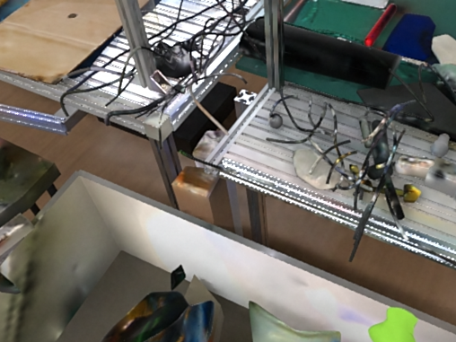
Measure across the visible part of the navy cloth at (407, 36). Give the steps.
Actual span ~ 10.0 cm
Endpoints: (391, 32), (430, 42)
Apparent span = sqrt((430 - 391)**2 + (42 - 32)**2) = 40 px
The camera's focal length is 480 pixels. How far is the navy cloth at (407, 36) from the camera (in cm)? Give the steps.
Distance = focal length * actual span / apparent span = 480 * 10.0 / 40 = 120.0 cm
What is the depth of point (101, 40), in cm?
112.2
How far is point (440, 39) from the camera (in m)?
1.173
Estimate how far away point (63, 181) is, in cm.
187.0
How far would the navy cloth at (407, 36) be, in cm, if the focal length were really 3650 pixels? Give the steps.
Distance = focal length * actual span / apparent span = 3650 * 10.0 / 40 = 912.5 cm
